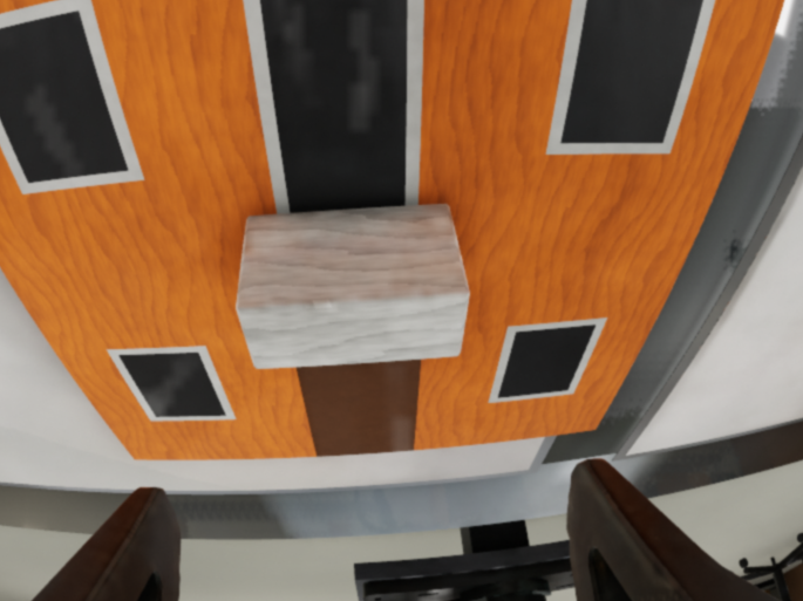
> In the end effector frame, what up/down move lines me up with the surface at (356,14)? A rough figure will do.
up 3 in
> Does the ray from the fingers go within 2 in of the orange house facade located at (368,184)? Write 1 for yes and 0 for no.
1
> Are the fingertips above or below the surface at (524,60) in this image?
below
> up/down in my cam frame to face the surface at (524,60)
up
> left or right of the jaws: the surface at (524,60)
right
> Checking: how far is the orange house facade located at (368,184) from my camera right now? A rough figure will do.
approx. 5 in
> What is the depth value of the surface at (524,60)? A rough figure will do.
approx. 4 in
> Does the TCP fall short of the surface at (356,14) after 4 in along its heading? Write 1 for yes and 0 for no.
0
